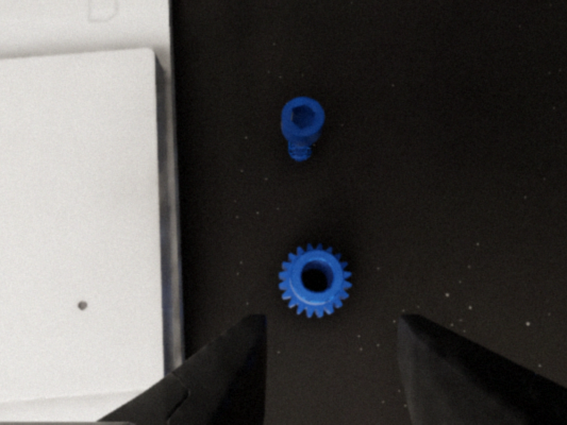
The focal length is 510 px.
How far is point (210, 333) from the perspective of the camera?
0.162 m

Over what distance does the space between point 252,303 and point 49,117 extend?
0.087 meters

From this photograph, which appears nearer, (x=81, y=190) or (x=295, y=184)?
(x=81, y=190)

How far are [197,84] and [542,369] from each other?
149 millimetres

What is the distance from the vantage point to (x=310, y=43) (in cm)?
18.6

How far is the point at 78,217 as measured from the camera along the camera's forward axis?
0.150 metres

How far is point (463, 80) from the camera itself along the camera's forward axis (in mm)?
183

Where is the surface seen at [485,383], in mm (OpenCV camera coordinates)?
(28, 24, 72)

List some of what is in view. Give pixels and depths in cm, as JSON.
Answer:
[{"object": "blue small cylindrical fastener", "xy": [302, 131], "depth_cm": 14.8}]

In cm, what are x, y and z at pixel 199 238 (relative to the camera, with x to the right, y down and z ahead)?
(-2.8, 0.9, 16.9)

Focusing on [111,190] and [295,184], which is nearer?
[111,190]

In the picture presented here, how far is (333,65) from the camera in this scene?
0.184 m

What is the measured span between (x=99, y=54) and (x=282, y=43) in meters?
0.064

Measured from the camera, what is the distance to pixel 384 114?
0.589 ft

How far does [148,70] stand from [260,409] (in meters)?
0.113

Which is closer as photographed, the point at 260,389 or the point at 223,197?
the point at 260,389

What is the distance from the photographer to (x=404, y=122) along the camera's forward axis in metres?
0.179

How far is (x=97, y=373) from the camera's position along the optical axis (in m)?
0.140
